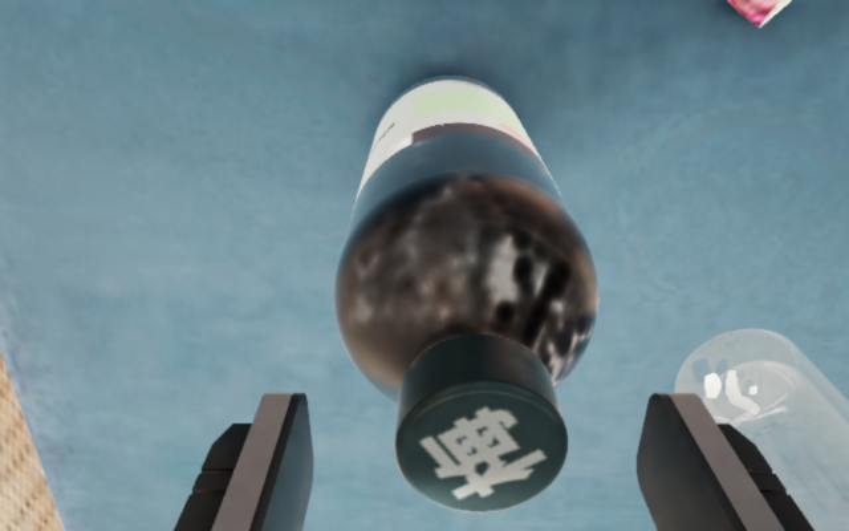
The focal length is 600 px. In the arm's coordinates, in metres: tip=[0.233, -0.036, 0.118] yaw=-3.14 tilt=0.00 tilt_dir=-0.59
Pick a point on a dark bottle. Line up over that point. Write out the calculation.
Dark bottle: at (472, 166)
Where the gripper would land: (446, 153)
Error right in the picture ≈ 0.002 m
Error up in the picture ≈ 0.036 m (as if seen from straight overhead; perspective puts the point's pixel below the landing spot)
Picture right, in the arm's axes = (cos(yaw), sin(yaw)) = (cos(-3.14), sin(-3.14)) = (-1.000, -0.002)
Picture up, in the arm's axes = (-sin(yaw), cos(yaw)) = (0.002, -1.000)
Move = error right · picture right + error up · picture up = 0.002 · (-1.000, -0.002) + 0.036 · (0.002, -1.000) = (-0.002, -0.036) m
Target = tip + move = (0.233, -0.036) + (-0.002, -0.036) = (0.231, -0.072) m
Length of the move = √((-0.002)² + (-0.036)²) = 0.036 m
Already lined up (within 0.02 m)? 0.036 ≥ 0.02, so no
